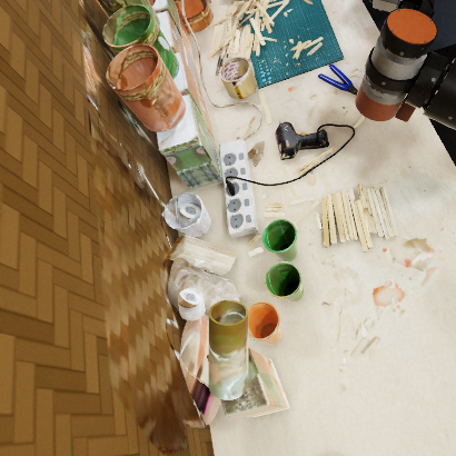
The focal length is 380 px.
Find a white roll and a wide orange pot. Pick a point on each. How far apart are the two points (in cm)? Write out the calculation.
White roll: pixel (189, 309), depth: about 66.5 cm
Wide orange pot: pixel (164, 106), depth: about 71.4 cm
Offset in the image plane: about 38.0 cm
Depth offset = 71.4 - 66.5 = 4.9 cm
Straight-line distance = sqrt(offset in the image plane^2 + depth offset^2) = sqrt(38.0^2 + 4.9^2) = 38.3 cm
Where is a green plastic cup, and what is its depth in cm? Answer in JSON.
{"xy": [276, 236], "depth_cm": 78.1}
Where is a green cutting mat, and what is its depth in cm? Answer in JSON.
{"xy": [267, 65], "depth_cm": 101.1}
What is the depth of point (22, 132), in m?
0.47
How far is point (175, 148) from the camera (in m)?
0.78
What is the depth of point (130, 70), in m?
0.73
